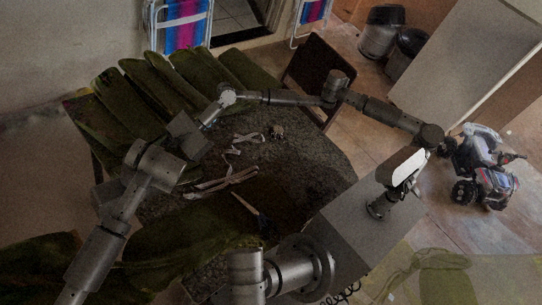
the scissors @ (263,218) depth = 1.2 m
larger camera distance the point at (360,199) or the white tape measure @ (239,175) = The white tape measure @ (239,175)
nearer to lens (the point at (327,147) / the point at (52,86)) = The point at (327,147)
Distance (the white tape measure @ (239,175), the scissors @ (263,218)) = 0.2 m
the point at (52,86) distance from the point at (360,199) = 2.0 m
